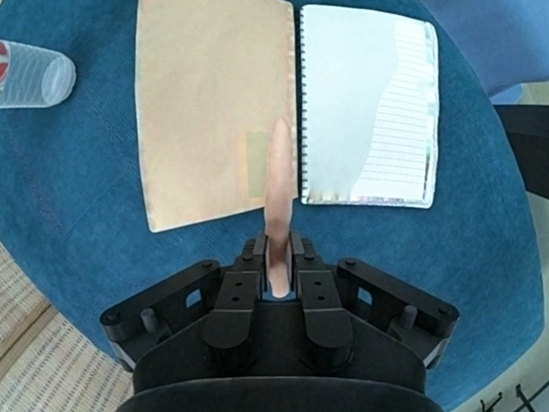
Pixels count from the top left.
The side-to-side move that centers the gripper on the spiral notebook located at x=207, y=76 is 55 mm to the left.
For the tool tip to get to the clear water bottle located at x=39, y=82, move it 242 mm to the left, 156 mm up and 46 mm forward.
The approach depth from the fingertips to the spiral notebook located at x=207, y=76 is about 56 mm.
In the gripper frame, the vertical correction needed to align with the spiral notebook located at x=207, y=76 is 118 mm up.
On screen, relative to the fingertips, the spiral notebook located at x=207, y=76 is higher.
